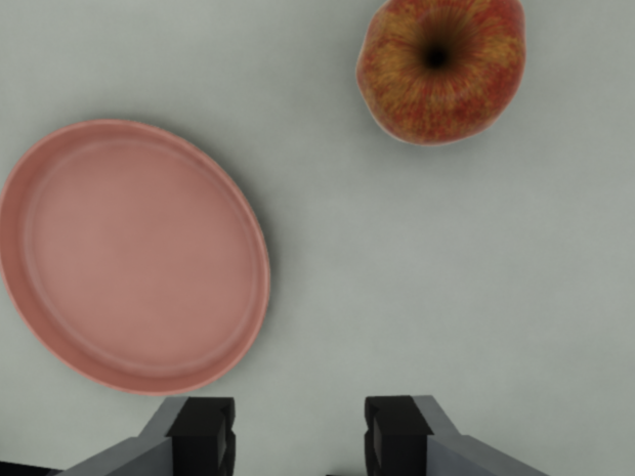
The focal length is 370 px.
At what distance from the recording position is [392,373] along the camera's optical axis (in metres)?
0.272

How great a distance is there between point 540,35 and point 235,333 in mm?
265

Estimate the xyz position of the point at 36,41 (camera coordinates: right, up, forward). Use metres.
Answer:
(-0.184, 0.128, 0.233)

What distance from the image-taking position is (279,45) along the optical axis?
22.1 cm

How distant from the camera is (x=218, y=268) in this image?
0.258 meters

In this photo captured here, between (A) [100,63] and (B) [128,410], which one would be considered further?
(B) [128,410]

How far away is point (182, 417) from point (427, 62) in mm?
166

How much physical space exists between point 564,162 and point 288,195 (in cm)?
16.7

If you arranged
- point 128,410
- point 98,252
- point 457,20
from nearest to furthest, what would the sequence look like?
1. point 457,20
2. point 98,252
3. point 128,410

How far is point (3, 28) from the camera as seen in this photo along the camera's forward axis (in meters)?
0.232

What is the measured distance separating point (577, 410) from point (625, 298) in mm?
87

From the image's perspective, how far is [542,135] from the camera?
0.726 feet

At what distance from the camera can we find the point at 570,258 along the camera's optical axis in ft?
0.782

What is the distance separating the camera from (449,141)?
178mm

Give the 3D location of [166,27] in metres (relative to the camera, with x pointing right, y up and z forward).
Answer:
(-0.094, 0.130, 0.224)

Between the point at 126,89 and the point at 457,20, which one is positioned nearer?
the point at 457,20

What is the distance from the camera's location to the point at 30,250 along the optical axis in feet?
0.877
